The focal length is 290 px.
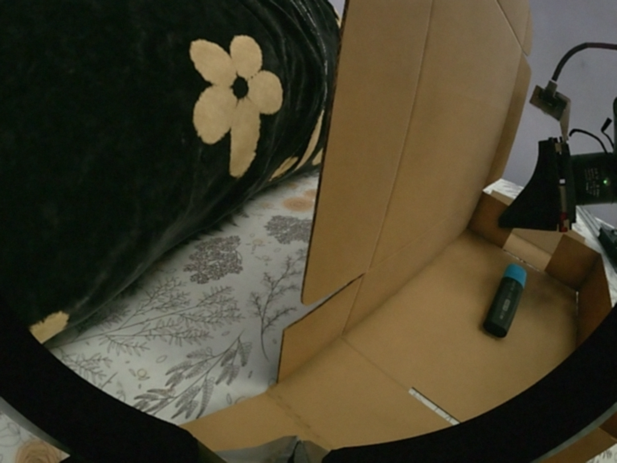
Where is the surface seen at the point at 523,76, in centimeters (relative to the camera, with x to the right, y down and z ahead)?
(25.6, -18.4, 24.2)

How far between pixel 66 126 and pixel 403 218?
19.4 centimetres

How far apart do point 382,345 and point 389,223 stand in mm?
91

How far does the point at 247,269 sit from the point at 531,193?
319 mm

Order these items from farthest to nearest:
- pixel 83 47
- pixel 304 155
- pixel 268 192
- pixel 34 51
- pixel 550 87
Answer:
pixel 268 192
pixel 304 155
pixel 550 87
pixel 83 47
pixel 34 51

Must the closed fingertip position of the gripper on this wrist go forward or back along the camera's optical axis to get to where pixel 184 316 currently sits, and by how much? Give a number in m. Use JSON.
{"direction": "forward", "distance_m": 0.110}

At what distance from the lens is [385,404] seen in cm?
14.5

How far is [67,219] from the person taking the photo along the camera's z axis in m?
0.119

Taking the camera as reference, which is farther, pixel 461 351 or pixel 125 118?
pixel 461 351

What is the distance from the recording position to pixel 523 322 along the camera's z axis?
20.4 centimetres

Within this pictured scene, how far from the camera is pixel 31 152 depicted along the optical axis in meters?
0.094

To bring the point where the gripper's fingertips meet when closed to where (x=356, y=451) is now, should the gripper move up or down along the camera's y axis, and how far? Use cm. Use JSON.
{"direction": "up", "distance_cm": 5.3}

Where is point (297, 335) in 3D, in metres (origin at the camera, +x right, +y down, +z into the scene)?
(-0.005, 0.050, 0.132)

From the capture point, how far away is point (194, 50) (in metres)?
0.163

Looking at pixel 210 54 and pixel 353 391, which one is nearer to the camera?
pixel 353 391

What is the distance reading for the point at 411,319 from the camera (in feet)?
0.677

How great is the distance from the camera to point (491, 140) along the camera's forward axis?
0.242 metres

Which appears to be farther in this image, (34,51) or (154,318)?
(154,318)

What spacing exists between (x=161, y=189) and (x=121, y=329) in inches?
4.11

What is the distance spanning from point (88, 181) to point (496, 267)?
37.3 centimetres

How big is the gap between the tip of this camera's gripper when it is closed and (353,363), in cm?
9.8

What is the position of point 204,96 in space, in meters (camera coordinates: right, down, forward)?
(-0.072, -0.093, 0.177)

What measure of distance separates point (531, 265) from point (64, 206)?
45.2 centimetres

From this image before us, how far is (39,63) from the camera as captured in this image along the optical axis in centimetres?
8.4

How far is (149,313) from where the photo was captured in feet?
0.607

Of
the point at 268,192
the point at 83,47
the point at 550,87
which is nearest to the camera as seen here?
the point at 83,47

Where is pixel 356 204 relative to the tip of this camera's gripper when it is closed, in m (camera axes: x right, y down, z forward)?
(0.021, -0.076, 0.028)
